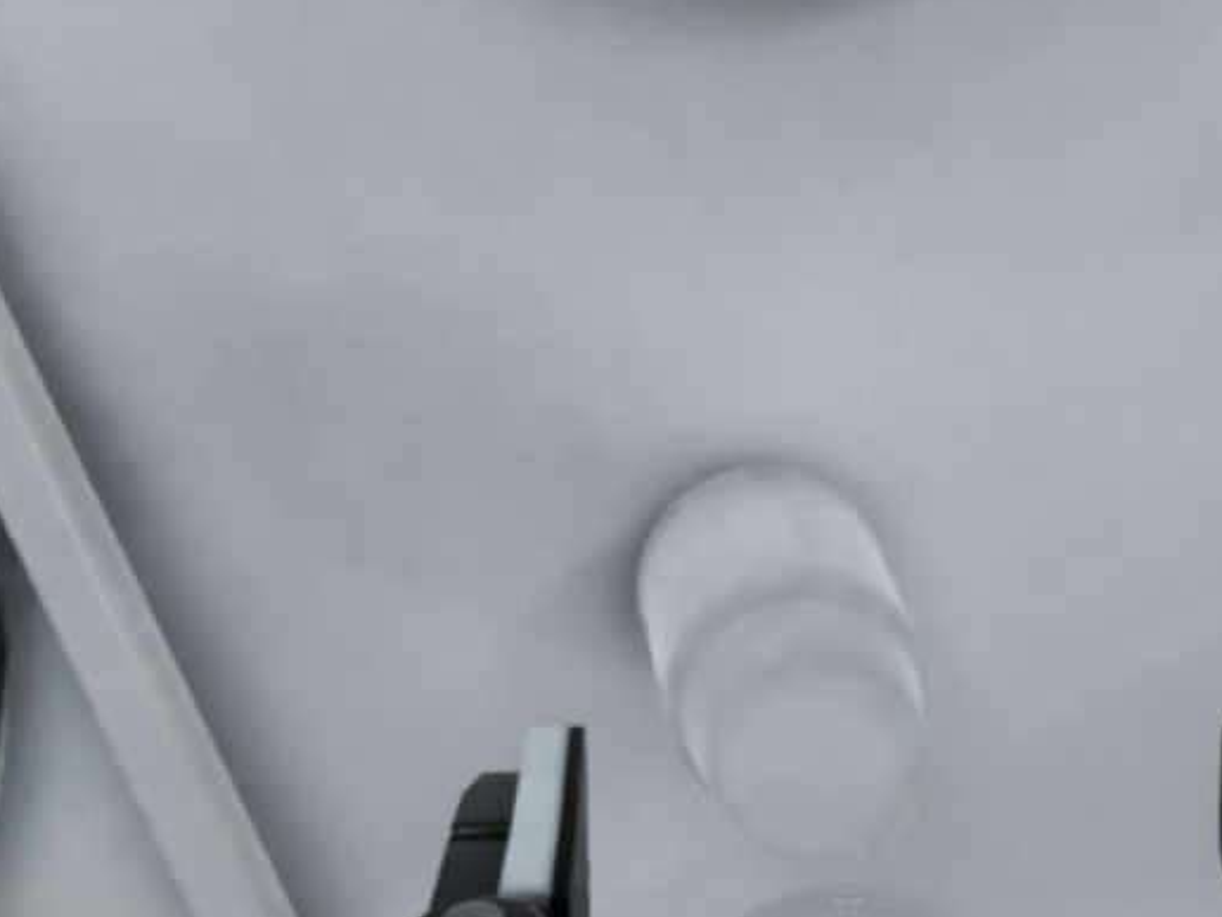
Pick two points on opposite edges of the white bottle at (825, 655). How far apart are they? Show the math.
Physical span ≈ 3.9 cm
Edge pixels: (660, 697), (916, 633)
Span in pixels = √((916 - 660)² + (697 - 633)²) = 264 px
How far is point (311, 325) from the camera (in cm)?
23.0
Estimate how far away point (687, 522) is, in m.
0.221
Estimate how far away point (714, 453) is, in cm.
23.4
